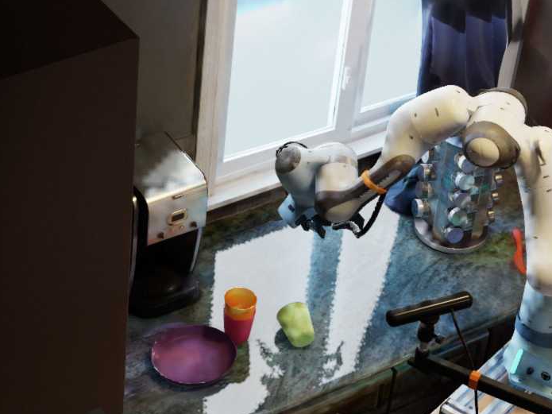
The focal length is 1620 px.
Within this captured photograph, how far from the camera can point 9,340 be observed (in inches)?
100.88

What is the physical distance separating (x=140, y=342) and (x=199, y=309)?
0.183 m

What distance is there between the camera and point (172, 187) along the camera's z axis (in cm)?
363.6

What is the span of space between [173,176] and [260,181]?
1.650 feet

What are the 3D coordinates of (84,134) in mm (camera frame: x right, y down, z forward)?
(-283, -107, 2395)

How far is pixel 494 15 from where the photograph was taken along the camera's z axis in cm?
412.5

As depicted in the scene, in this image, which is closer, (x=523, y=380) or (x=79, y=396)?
(x=79, y=396)

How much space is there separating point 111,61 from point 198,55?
1.431m

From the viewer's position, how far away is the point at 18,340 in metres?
2.575

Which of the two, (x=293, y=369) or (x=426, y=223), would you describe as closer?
(x=293, y=369)

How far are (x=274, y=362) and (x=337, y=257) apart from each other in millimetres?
420

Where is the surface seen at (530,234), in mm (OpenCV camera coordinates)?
(545, 59, 3457)

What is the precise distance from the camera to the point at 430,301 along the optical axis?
306.8cm

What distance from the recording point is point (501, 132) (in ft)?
10.902

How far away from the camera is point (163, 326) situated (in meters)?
3.785

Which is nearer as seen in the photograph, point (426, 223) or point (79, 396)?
point (79, 396)

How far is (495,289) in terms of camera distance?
3.988 meters

